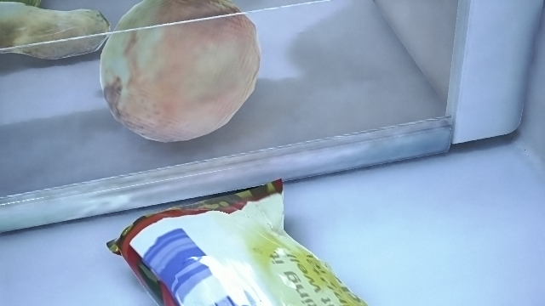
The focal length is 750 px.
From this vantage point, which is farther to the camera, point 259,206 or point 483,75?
point 483,75

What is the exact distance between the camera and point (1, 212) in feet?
1.02

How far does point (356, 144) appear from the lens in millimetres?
329

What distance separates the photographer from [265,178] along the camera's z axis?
0.33 m

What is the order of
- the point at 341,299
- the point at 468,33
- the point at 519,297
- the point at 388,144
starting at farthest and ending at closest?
the point at 388,144 → the point at 468,33 → the point at 519,297 → the point at 341,299

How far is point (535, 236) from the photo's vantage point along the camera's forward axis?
30.1 centimetres

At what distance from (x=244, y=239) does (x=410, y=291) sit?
7.0cm

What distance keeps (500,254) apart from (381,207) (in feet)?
0.17

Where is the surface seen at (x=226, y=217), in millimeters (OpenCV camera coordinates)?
(-17, 24, 275)

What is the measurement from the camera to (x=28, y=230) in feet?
1.05

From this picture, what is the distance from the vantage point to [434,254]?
0.973 ft

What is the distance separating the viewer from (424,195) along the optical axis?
0.32 m

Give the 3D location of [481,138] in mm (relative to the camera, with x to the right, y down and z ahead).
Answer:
(99, -7, 352)

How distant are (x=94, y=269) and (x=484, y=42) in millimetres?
184

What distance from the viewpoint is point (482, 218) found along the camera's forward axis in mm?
311

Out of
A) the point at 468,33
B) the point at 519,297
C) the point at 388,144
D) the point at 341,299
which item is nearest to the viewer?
the point at 341,299

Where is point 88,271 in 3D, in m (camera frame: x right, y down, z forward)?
(-0.074, 0.048, 0.300)

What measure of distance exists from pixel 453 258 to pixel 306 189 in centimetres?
7.2

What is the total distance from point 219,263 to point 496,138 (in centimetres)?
16.6

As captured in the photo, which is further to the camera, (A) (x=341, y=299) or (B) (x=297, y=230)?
(B) (x=297, y=230)

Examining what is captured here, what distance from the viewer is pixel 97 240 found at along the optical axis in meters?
0.31

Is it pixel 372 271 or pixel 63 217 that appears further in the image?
pixel 63 217
